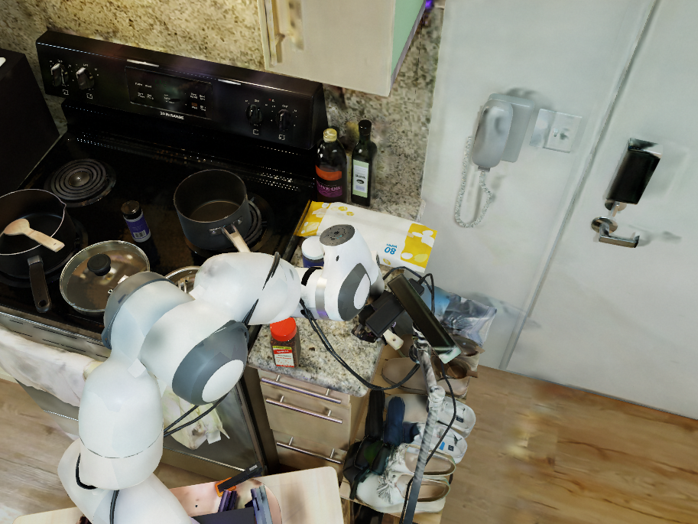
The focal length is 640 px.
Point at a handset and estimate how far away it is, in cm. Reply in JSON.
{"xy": [495, 144], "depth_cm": 148.7}
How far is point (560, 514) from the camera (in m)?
2.09
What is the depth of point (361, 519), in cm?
205.1
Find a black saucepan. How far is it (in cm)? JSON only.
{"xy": [199, 198], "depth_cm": 165.4}
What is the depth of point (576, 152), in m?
1.53
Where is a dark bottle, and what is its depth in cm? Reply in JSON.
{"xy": [359, 184], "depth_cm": 170.2}
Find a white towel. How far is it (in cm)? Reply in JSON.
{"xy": [47, 364], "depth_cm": 149.4}
